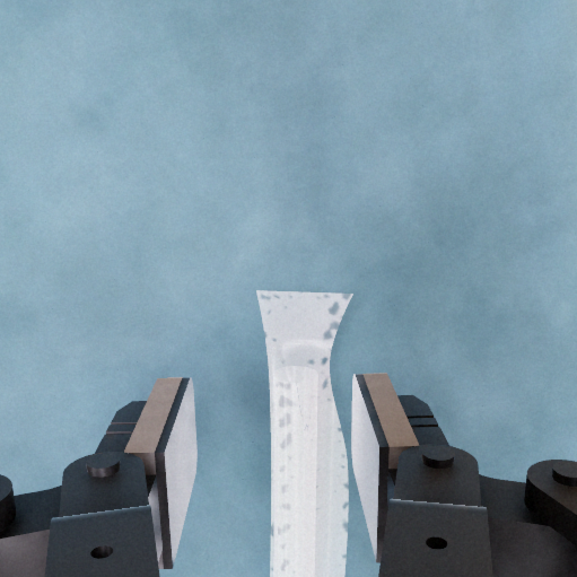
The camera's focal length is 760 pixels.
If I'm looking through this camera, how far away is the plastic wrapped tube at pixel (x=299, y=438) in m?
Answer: 0.189m
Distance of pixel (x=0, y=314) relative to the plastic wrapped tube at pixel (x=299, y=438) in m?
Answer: 0.081m
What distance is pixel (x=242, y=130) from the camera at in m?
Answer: 0.181m
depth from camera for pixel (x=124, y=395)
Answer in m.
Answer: 0.198m
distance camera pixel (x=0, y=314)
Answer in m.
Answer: 0.192m
